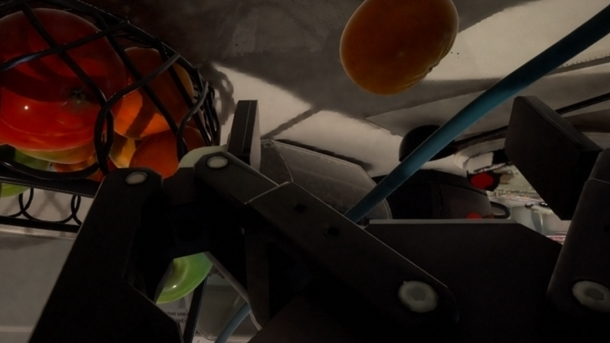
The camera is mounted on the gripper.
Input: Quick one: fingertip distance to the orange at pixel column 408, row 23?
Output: roughly 40 millimeters
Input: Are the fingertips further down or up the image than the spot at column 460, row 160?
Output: up
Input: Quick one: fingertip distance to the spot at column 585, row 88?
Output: roughly 206 millimeters
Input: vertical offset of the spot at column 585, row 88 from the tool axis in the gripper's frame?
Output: down by 43 millimeters
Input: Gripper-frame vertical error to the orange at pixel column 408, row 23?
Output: up by 24 millimeters
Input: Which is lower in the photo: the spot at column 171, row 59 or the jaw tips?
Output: the jaw tips
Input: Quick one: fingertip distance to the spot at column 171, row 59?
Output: roughly 123 millimeters
